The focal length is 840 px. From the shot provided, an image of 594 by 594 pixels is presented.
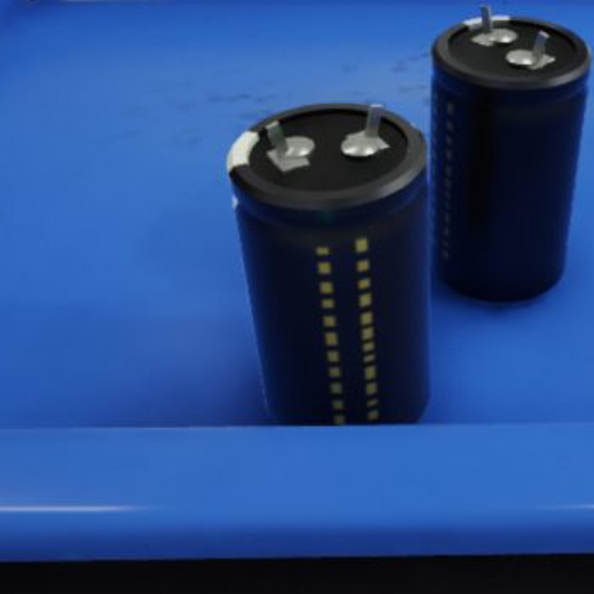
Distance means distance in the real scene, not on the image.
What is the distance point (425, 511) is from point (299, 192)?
1.75 inches

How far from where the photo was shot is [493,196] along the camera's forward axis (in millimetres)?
154

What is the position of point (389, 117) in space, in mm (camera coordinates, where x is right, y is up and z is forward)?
(15, 28, 130)

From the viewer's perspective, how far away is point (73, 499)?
0.11 m

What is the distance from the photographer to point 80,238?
0.20 metres

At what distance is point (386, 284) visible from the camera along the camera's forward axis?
0.12 meters

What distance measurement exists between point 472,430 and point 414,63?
0.565 feet

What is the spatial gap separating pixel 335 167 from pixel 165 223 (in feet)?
0.29

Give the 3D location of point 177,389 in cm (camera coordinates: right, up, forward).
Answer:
(-2.1, -1.6, 16.5)

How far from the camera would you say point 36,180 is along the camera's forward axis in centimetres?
22.1

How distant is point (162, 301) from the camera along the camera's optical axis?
0.601 feet

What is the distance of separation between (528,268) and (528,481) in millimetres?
68

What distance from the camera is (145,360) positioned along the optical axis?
17.1 cm

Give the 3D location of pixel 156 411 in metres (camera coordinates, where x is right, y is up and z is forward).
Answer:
(-0.024, -0.020, 0.161)

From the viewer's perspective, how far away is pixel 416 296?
0.434 ft

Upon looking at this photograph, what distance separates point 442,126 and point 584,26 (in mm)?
152

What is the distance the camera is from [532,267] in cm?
16.6

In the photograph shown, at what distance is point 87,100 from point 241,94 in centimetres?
4.5
